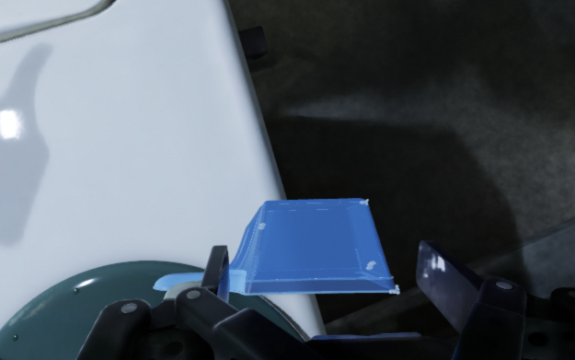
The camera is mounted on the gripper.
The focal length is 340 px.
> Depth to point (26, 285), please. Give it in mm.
Maybe 208 mm.
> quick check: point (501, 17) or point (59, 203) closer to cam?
Should be point (59, 203).
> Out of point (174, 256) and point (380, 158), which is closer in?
Looks like point (174, 256).
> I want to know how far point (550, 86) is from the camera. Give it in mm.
Estimated at 1225 mm.
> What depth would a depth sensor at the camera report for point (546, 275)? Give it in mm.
The camera is 1138 mm from point (546, 275).
